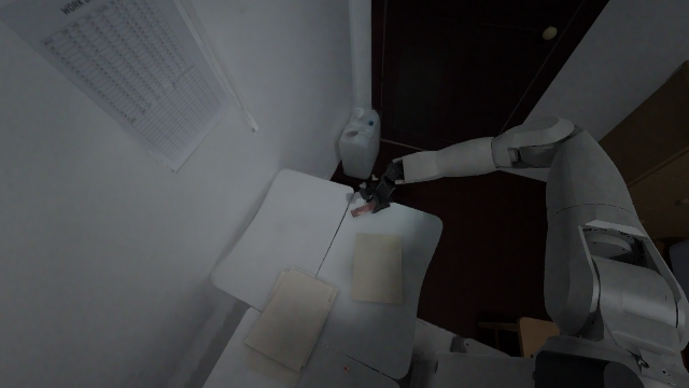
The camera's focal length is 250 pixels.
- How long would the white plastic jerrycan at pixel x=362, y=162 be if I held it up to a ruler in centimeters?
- 51.5 centimetres
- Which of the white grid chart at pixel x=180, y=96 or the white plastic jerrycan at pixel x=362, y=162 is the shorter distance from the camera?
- the white grid chart
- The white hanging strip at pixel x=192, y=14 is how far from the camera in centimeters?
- 63.6 centimetres
